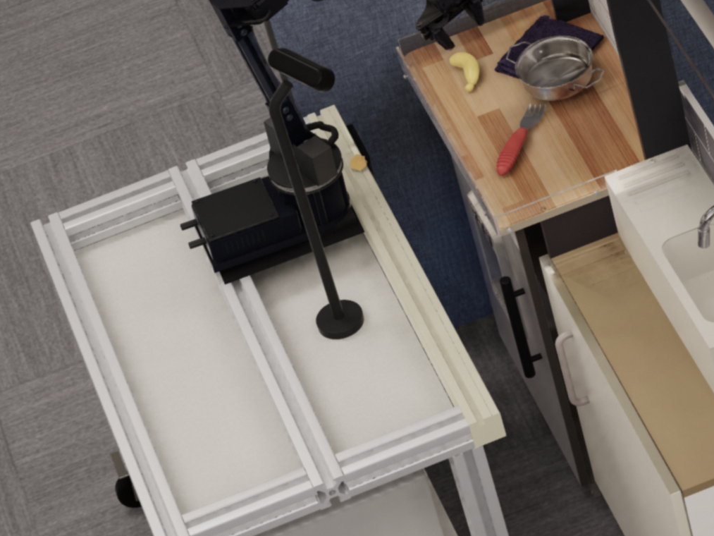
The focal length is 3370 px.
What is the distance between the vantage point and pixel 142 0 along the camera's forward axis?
5656 mm

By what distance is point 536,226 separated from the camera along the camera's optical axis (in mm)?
4592

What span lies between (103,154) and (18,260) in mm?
255

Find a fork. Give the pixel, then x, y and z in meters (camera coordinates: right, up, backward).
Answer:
(512,149), at (0.199, 0.152, -4.308)

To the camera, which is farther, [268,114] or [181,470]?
[268,114]

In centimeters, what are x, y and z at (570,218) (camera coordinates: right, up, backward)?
(27.0, 6.3, -425.3)

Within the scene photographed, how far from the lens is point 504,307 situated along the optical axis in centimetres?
455.6

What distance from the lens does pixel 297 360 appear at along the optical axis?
13.755 feet

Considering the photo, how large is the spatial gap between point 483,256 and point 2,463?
826mm

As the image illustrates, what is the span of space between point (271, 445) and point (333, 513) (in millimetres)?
149

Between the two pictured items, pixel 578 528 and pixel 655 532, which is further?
pixel 578 528

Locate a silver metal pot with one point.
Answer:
(564, 58)

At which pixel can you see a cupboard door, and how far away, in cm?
[658, 519], 410.7 cm

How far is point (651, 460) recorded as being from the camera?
3984 mm

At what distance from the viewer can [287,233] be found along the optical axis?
4.268m

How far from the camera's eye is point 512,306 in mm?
4377

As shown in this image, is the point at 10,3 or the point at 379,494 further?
the point at 10,3

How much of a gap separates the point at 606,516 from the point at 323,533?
1.708 ft

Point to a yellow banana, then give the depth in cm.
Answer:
[470,69], 444.2 cm

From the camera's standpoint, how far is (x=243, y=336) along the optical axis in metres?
4.195

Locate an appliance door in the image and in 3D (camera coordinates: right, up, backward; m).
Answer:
[511, 299], at (0.200, -0.041, -4.369)

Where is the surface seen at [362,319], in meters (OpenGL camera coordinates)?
(0.007, -0.065, -4.211)
